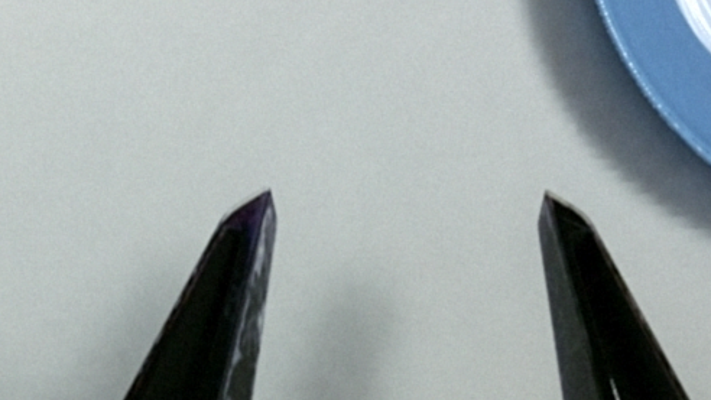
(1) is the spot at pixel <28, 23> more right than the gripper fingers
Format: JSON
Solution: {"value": false}
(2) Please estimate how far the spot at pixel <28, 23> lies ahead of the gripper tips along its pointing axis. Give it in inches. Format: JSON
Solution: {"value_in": 4.1}
